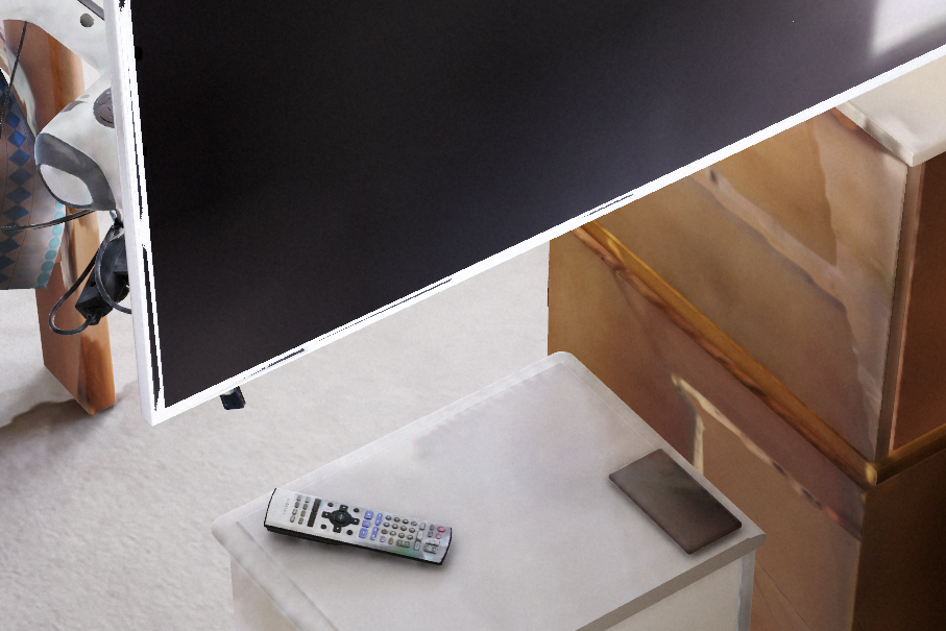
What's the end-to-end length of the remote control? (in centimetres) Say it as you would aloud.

Nineteen centimetres

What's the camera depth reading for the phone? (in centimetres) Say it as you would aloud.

Three hundred fifty centimetres

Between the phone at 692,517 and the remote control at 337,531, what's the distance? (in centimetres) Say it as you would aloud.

Thirty-seven centimetres

